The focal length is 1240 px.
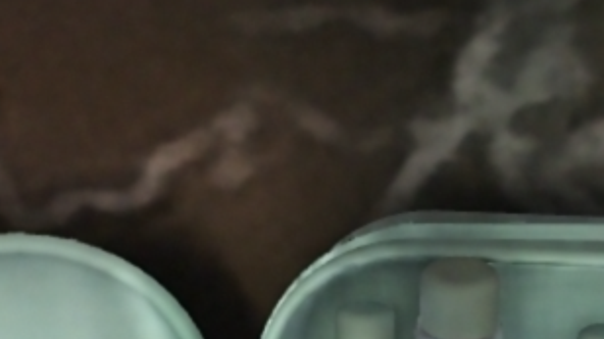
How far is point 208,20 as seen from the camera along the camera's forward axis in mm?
136

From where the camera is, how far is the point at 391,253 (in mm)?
113

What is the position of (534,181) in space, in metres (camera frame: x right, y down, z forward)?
(0.025, 0.001, 0.130)

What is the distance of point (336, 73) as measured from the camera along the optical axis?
13.3cm

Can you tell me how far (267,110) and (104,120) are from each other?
1.8cm

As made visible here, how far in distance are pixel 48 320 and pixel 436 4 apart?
0.050 meters

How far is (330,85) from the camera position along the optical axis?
134 mm

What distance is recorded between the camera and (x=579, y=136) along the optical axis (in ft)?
0.420

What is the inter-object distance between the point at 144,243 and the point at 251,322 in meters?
0.015

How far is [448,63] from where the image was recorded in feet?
0.427

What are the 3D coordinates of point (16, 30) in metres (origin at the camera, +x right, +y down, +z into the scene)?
(-0.031, -0.015, 0.141)

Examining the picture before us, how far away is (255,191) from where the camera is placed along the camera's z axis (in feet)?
0.452

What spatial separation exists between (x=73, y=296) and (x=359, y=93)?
1.45 inches

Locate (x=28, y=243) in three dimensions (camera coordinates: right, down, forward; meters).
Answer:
(-0.024, 0.007, 0.111)

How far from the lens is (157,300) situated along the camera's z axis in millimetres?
115

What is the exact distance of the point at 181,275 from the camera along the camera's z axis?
5.58 inches
